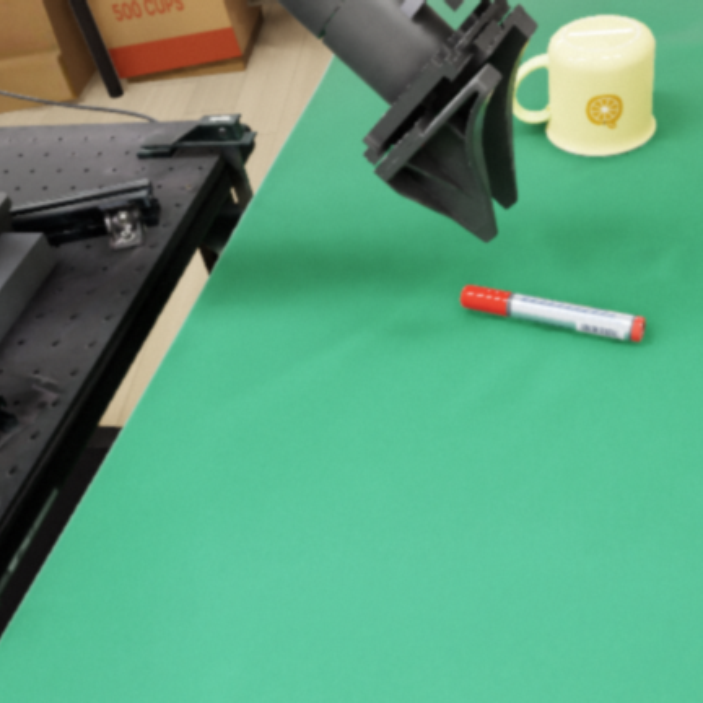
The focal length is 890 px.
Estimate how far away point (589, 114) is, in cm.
73.2
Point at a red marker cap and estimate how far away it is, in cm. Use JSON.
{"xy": [469, 300], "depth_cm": 62.2}
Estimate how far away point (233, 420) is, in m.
0.585
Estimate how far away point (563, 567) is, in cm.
47.5
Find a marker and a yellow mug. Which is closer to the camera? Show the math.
Marker: pixel (581, 316), depth ≈ 59.2 cm
Yellow mug: pixel (594, 57), depth ≈ 70.3 cm
Depths: 59.2 < 70.3
Answer: marker
